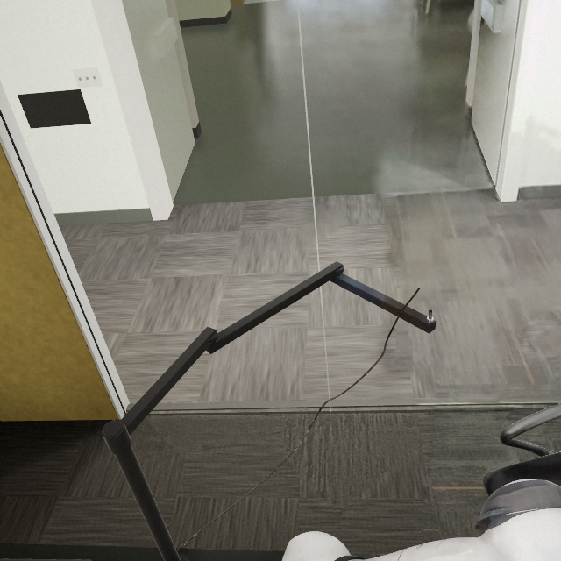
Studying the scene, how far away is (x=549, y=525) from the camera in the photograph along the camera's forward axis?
0.64 m

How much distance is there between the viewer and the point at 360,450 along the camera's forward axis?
2.37 meters

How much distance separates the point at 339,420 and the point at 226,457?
51.8cm

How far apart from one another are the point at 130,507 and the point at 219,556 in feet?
3.79

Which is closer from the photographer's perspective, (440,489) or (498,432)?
(440,489)

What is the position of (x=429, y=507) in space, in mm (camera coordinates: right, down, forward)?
(561, 858, 2130)

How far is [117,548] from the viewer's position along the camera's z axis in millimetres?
1295

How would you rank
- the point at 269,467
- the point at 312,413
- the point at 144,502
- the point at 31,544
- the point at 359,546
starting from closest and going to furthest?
the point at 144,502, the point at 31,544, the point at 359,546, the point at 269,467, the point at 312,413

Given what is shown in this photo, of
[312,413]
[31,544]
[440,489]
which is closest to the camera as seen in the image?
[31,544]

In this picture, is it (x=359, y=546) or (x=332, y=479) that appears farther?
(x=332, y=479)

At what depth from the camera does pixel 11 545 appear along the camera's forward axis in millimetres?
1329

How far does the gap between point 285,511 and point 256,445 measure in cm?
33.6

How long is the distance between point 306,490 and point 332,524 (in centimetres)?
17.6

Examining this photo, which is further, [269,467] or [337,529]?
[269,467]

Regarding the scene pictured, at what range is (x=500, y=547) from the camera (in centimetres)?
64.1

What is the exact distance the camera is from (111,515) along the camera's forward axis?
2244mm

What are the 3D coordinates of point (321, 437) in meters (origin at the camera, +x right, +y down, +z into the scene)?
(0.176, 0.679, 2.435)

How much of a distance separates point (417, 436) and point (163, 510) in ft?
3.56

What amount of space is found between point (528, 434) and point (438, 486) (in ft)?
1.53

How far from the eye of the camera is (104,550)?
129.5 centimetres

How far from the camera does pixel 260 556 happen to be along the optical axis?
1.24 metres

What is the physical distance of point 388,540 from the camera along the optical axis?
2.05m

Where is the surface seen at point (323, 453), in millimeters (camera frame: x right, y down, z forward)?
(179, 727, 2370)
